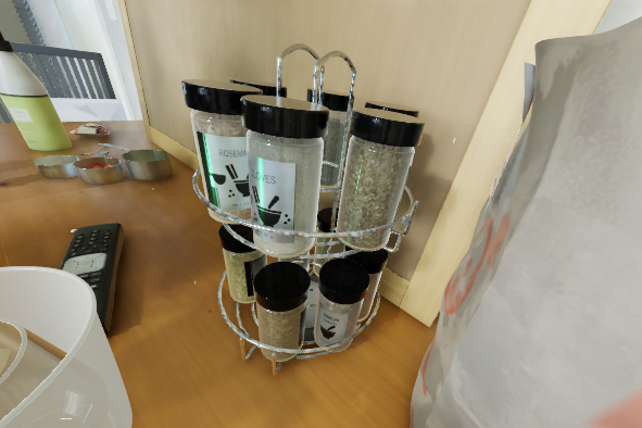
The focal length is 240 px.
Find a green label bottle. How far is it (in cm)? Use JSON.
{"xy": [41, 131], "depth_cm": 54.2}
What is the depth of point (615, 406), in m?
0.100
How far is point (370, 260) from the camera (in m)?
0.233
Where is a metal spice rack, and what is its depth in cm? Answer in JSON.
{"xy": [310, 319], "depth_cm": 28.1}
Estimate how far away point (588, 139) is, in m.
0.088
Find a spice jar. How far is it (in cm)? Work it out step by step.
Position in the image: (278, 325)
Edge pixels: (258, 327), (305, 324)
Size in the image = sqrt((305 - 258)^2 + (327 - 324)^2) = 47 px
Real size: about 3.9 cm
Distance from the camera = focal length * real size / size in the image = 240 * 3.9 / 47 = 19.9 cm
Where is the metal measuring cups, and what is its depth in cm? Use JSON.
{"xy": [66, 171], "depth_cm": 47.1}
